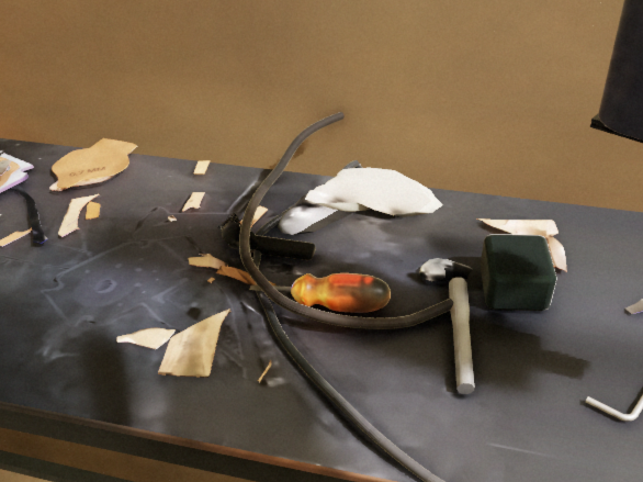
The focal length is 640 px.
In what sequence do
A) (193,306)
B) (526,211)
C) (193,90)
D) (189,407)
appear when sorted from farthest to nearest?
(193,90)
(526,211)
(193,306)
(189,407)

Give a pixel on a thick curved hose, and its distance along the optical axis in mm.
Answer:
[278,169], 593 mm

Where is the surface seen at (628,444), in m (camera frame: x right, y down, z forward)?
(0.185, 0.123, 0.374)

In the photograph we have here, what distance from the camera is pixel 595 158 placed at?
63.8cm

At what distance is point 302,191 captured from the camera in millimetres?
616

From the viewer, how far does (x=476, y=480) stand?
14.20 inches

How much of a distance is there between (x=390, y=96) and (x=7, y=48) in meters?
0.446

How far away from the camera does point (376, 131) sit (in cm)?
69.0

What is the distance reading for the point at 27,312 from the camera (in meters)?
0.498

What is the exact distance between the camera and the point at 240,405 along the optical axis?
414 millimetres

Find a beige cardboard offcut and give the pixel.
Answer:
(180, 357)

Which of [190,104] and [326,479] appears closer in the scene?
[326,479]

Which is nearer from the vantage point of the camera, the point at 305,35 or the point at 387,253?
the point at 387,253

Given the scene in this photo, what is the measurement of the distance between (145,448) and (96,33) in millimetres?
487

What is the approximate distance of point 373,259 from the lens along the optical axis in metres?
0.528

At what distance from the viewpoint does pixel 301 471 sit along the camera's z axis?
0.380m

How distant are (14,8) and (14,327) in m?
0.413

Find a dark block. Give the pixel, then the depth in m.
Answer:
[522,286], 0.454 m

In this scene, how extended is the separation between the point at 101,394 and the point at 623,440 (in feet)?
1.099

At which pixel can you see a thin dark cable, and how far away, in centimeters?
[407,462], 36.4 centimeters

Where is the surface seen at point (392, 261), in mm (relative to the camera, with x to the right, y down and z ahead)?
(58, 18, 525)
